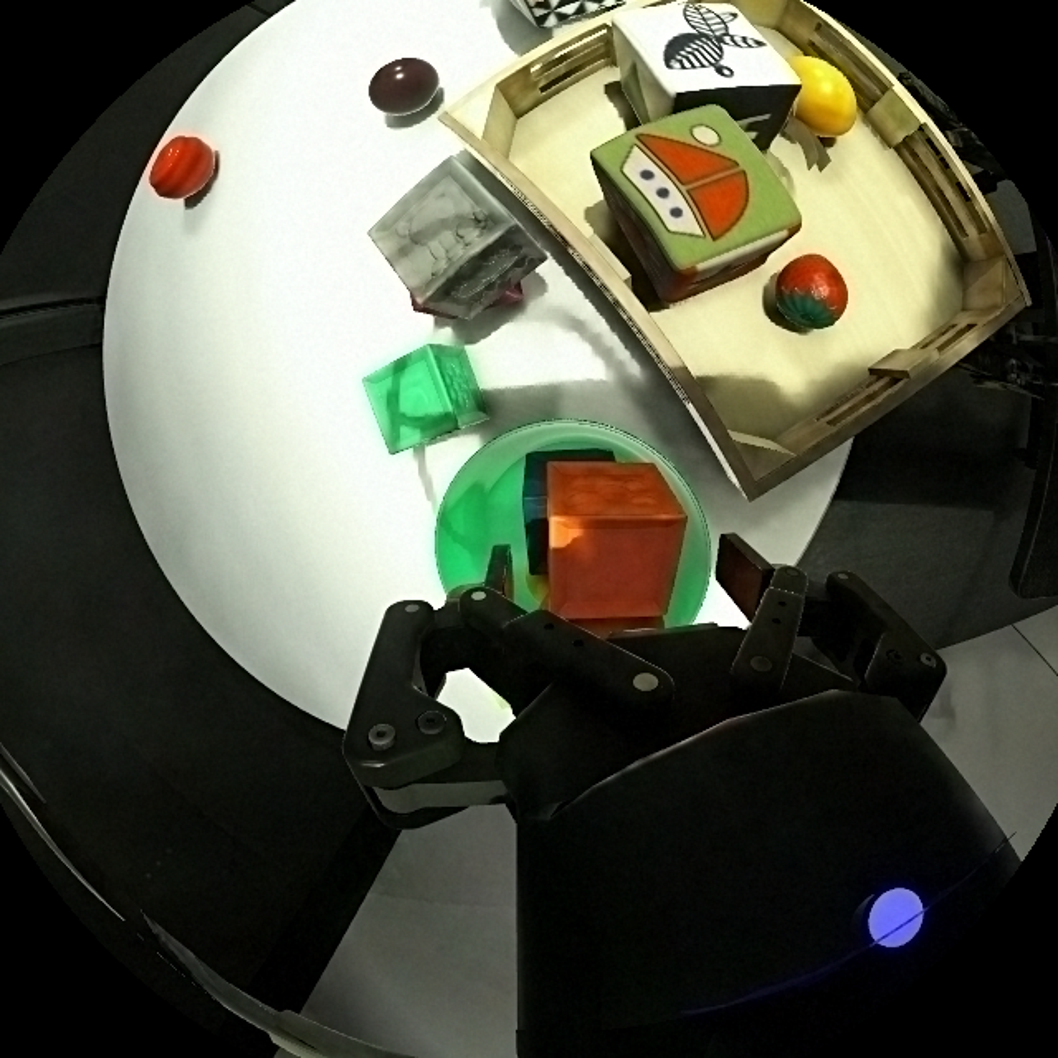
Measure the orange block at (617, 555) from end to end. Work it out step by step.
Physical size ~ 7.4 cm
Endpoints: (617, 461), (617, 617)
Size in the image = 617 - 461 = 156 px
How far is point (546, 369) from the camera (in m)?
0.26
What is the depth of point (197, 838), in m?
0.48
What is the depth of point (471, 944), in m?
0.57
